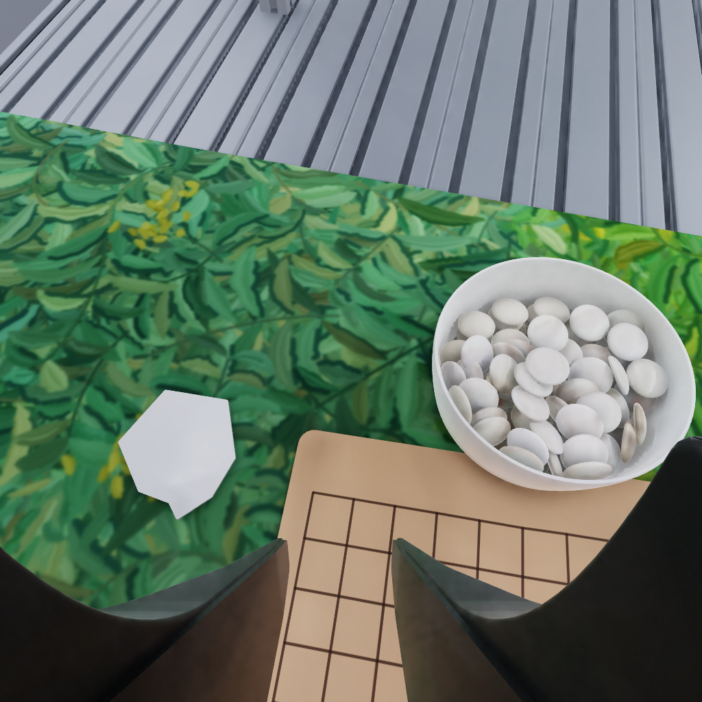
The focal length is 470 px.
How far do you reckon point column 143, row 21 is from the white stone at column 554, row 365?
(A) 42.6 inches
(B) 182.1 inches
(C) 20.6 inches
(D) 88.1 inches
(C) 20.6 inches
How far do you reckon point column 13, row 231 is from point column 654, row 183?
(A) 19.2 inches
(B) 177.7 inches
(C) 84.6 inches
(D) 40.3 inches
(A) 19.2 inches
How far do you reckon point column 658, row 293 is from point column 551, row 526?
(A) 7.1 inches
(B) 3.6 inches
(A) 7.1 inches
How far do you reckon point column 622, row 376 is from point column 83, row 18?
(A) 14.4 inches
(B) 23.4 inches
(B) 23.4 inches
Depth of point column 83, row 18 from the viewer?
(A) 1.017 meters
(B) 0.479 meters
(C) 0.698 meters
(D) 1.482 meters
(B) 0.479 meters
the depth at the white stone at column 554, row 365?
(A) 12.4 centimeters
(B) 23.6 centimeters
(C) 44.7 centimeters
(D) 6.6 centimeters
(B) 23.6 centimeters
